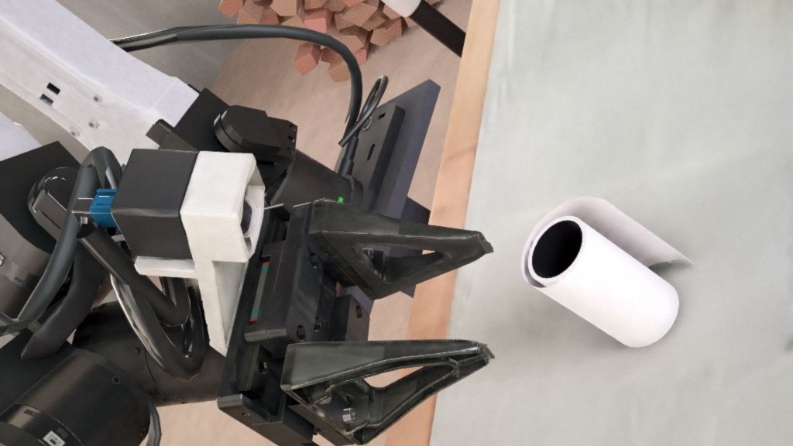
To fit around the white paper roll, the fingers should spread 42 mm.
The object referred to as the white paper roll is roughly 64 mm long.
